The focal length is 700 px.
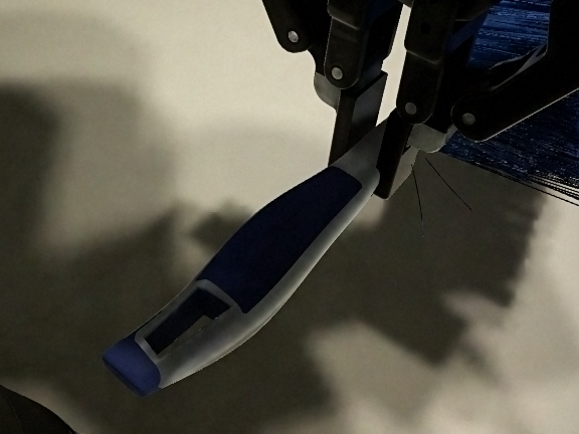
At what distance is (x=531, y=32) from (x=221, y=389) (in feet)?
0.603

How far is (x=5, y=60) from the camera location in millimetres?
386

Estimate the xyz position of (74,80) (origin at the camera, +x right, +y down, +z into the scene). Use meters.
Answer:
(-0.118, -0.075, 0.381)

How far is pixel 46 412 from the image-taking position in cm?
17.5

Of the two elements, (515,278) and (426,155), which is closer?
(515,278)

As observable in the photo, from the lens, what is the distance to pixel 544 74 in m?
0.185

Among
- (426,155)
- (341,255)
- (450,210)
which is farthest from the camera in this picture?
(426,155)

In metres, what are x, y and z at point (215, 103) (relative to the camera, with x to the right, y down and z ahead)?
(-0.041, -0.062, 0.381)

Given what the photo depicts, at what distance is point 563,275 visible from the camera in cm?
32.8

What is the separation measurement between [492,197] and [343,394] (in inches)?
5.49

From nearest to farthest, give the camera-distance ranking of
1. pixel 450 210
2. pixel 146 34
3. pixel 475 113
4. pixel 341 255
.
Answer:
pixel 475 113
pixel 341 255
pixel 450 210
pixel 146 34

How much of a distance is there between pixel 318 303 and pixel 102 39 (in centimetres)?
21.4

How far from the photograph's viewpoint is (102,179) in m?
0.337

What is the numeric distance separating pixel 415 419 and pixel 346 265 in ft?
0.251

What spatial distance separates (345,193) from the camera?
23.3 centimetres

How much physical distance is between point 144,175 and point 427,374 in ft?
0.536

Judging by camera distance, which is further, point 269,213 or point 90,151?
point 90,151

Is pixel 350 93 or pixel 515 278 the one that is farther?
pixel 515 278

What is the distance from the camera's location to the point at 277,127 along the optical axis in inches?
14.72

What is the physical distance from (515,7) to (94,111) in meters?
0.214

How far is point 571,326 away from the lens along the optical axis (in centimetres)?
31.0

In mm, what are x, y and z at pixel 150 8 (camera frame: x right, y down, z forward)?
(-87, -130, 432)

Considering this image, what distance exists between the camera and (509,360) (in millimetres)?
295
